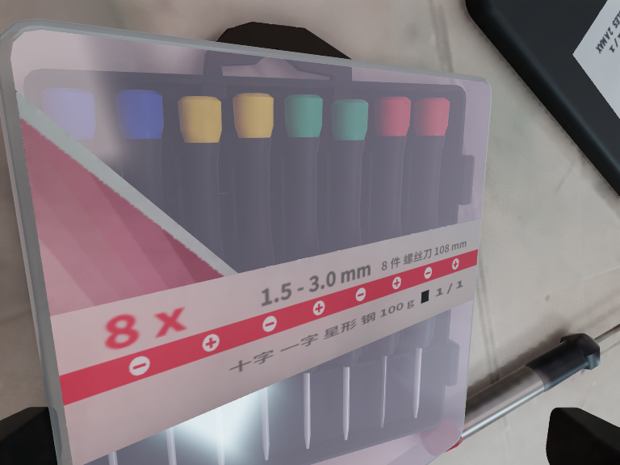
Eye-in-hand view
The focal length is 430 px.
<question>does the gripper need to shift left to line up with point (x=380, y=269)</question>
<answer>no</answer>
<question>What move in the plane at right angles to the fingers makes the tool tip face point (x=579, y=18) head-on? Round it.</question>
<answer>right by 0.09 m, up by 0.09 m</answer>
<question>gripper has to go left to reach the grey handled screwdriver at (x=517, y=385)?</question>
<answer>no</answer>
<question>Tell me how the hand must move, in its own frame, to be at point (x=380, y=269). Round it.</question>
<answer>right by 0.02 m, up by 0.02 m, forward by 0.04 m</answer>
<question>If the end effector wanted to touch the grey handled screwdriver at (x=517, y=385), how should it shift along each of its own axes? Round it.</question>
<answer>right by 0.08 m, down by 0.04 m, forward by 0.09 m</answer>
